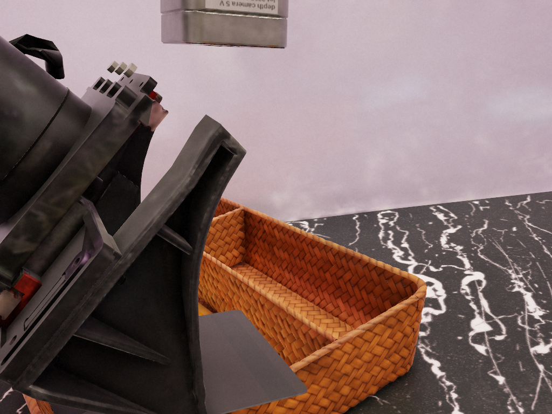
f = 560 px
distance pixel (4, 248) and pixel (13, 67)
(A) 2.4 inches
(B) 1.6 inches
Answer: A
Please tell me the depth of pixel (4, 248) as seen from the camera.
(A) 11.1 inches
(B) 7.1 inches
Answer: B
What's the depth of pixel (204, 277) in this frame?
(A) 33.4 inches
(B) 19.6 inches
Answer: B
